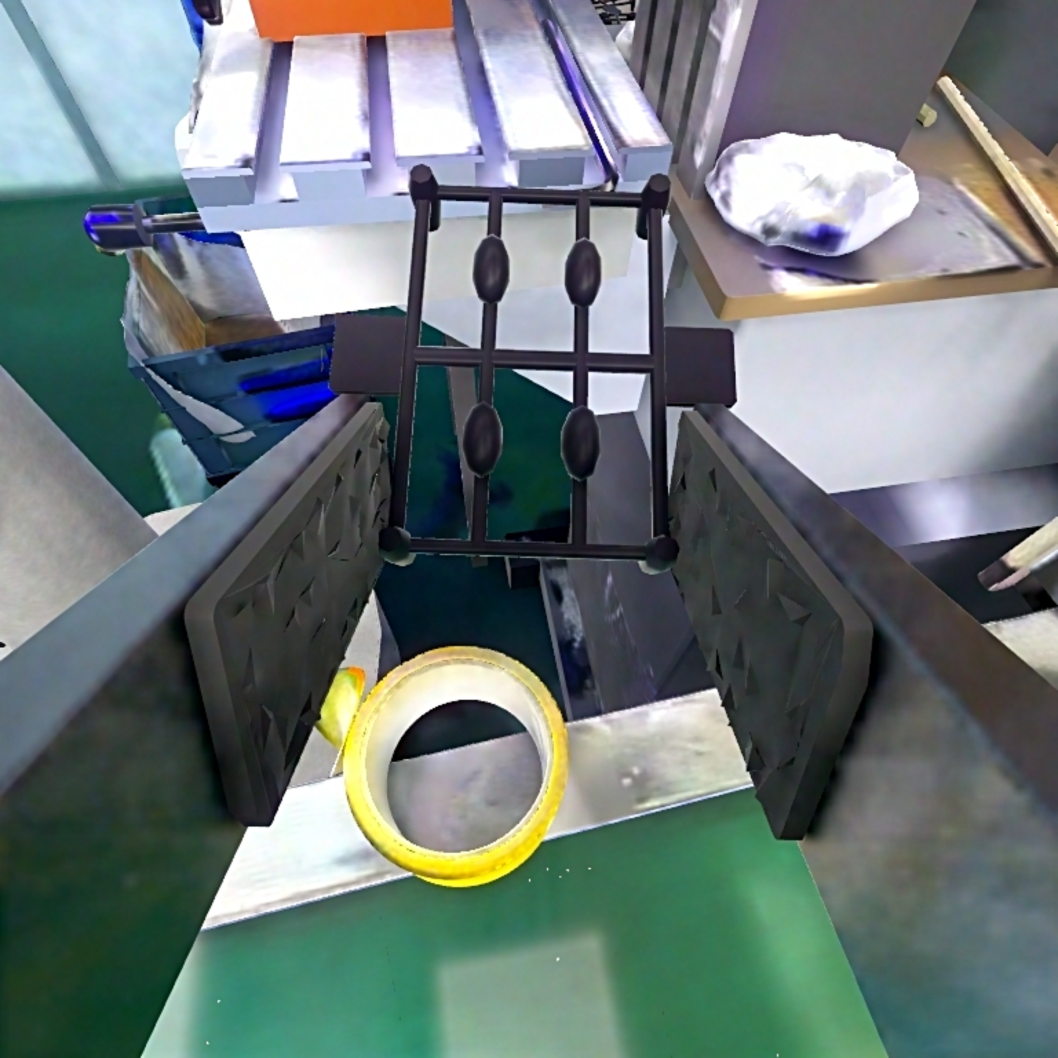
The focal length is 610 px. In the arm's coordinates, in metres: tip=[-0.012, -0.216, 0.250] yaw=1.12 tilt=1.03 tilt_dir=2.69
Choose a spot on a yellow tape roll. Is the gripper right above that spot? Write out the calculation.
Yellow tape roll: pixel (511, 686)
Spot straight below the gripper: (518, 779)
Gap right in the image ≈ -0.004 m
Gap up in the image ≈ 0.031 m
Image right, in the arm's axes = (cos(yaw), sin(yaw)) = (cos(1.12), sin(1.12)) = (0.436, 0.900)
Image up, in the arm's axes = (-sin(yaw), cos(yaw)) = (-0.900, 0.436)
Move = gap right · image right + gap up · image up = -0.004 · (0.436, 0.900) + 0.031 · (-0.900, 0.436) = (-0.030, 0.010) m
Target = tip + move = (-0.012, -0.216) + (-0.030, 0.010) = (-0.042, -0.206) m
Length of the move = √((-0.030)² + 0.010²) = 0.032 m
Lined up (within 0.02 m)? 0.032 ≥ 0.02, so no
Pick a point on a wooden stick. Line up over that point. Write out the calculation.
Wooden stick: pixel (1014, 183)
Spot straight below the gripper: (518, 779)
Gap right in the image ≈ 0.236 m
Gap up in the image ≈ 0.255 m
Image right, in the arm's axes = (cos(yaw), sin(yaw)) = (cos(1.12), sin(1.12)) = (0.436, 0.900)
Image up, in the arm's axes = (-sin(yaw), cos(yaw)) = (-0.900, 0.436)
Move = gap right · image right + gap up · image up = 0.236 · (0.436, 0.900) + 0.255 · (-0.900, 0.436) = (-0.127, 0.324) m
Target = tip + move = (-0.012, -0.216) + (-0.127, 0.324) = (-0.139, 0.108) m
Length of the move = √((-0.127)² + 0.324²) = 0.348 m
Lined up to begin with (within 0.02 m)? 0.348 ≥ 0.02, so no
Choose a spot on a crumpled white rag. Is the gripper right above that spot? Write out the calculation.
Crumpled white rag: pixel (858, 203)
Spot straight below the gripper: (518, 779)
Gap right in the image ≈ 0.133 m
Gap up in the image ≈ 0.196 m
Image right, in the arm's axes = (cos(yaw), sin(yaw)) = (cos(1.12), sin(1.12)) = (0.436, 0.900)
Image up, in the arm's axes = (-sin(yaw), cos(yaw)) = (-0.900, 0.436)
Move = gap right · image right + gap up · image up = 0.133 · (0.436, 0.900) + 0.196 · (-0.900, 0.436) = (-0.118, 0.205) m
Target = tip + move = (-0.012, -0.216) + (-0.118, 0.205) = (-0.130, -0.011) m
Length of the move = √((-0.118)² + 0.205²) = 0.237 m
Lined up (within 0.02 m)? 0.237 ≥ 0.02, so no
